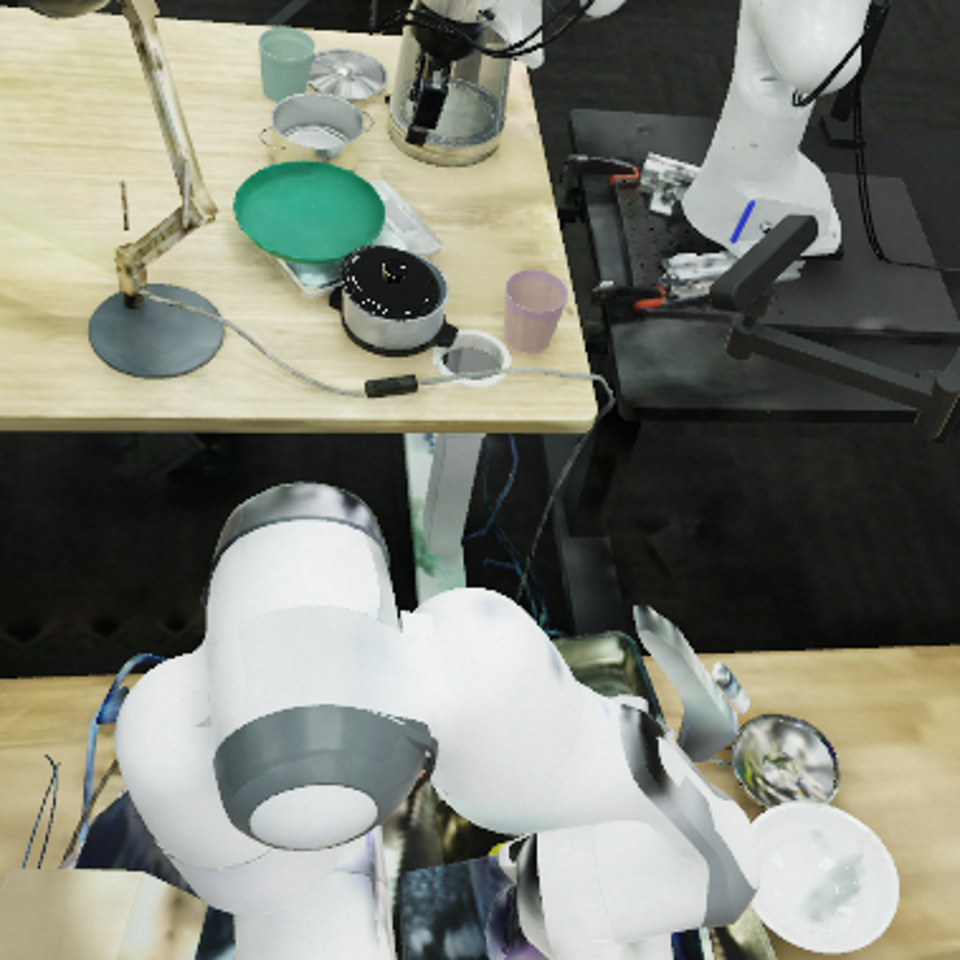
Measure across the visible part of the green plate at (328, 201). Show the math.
Real size: about 18.4 cm
Edges: (233, 212), (384, 212)
Size in the image = 384 - 233 = 151 px
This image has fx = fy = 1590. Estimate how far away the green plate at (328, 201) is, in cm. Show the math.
Depth = focal length * real size / size in the image = 1590 * 18.4 / 151 = 193.7 cm
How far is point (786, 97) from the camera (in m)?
2.026
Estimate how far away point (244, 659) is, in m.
0.855
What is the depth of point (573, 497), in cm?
258.0
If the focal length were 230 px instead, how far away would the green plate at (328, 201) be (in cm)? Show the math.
Depth = focal length * real size / size in the image = 230 * 18.4 / 151 = 28.0 cm
